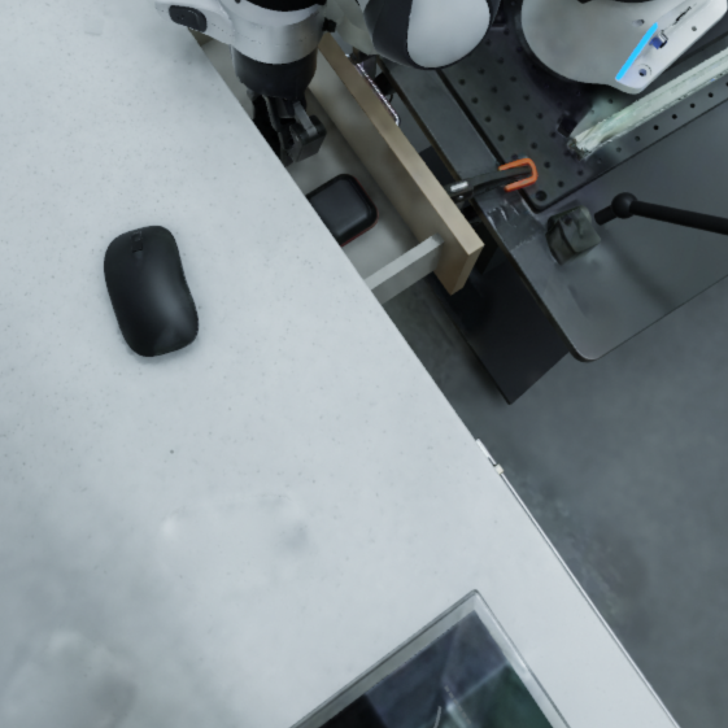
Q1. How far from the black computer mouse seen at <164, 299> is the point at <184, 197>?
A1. It comes to 103 millimeters.

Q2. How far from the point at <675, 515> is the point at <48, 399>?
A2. It comes to 1268 millimeters.

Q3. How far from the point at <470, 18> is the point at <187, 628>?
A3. It comes to 492 millimeters.

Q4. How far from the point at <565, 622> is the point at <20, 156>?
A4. It comes to 601 millimeters.

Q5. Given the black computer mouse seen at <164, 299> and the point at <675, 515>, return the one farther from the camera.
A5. The point at <675, 515>, I'd say.

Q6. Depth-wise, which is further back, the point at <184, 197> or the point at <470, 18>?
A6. It would be the point at <184, 197>.

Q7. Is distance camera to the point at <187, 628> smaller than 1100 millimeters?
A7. yes

